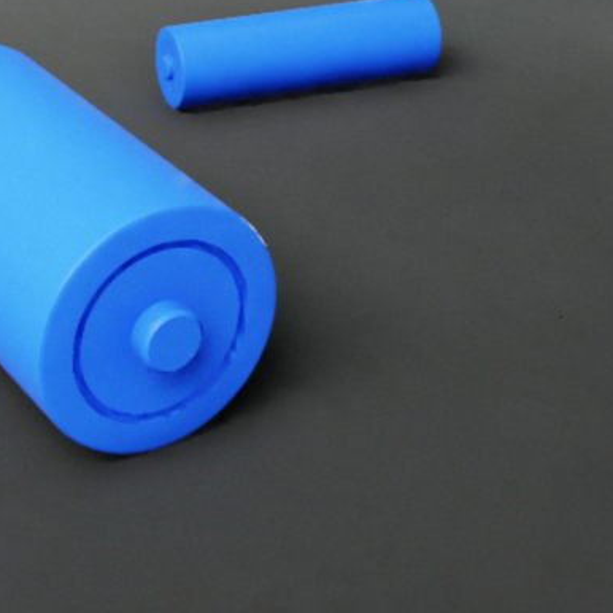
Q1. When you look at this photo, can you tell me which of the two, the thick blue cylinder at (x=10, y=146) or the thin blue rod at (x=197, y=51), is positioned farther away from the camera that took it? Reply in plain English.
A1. Between the thick blue cylinder at (x=10, y=146) and the thin blue rod at (x=197, y=51), the object deeper in the scene is the thin blue rod.

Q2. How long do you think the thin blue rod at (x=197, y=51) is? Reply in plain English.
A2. From one end to the other, the thin blue rod at (x=197, y=51) is roughly 5.2 cm.

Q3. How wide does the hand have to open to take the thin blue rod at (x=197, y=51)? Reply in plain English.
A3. The real width of the thin blue rod at (x=197, y=51) is roughly 1.4 cm.

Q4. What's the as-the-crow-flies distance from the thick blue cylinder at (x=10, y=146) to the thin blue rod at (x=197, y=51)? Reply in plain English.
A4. The real-world distance between the thick blue cylinder at (x=10, y=146) and the thin blue rod at (x=197, y=51) is approximately 8.6 cm.

